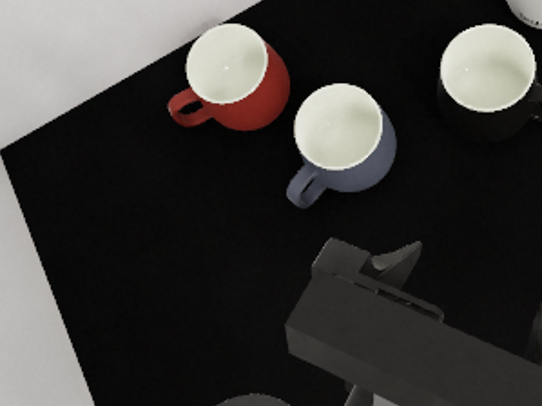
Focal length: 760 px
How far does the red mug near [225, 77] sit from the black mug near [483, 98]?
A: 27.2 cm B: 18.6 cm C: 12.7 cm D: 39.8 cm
A
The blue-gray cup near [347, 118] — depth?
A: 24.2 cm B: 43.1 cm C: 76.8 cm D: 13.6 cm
C
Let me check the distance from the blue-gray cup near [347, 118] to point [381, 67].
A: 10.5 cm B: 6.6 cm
B
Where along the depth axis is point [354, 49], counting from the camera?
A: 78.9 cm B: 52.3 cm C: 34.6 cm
A
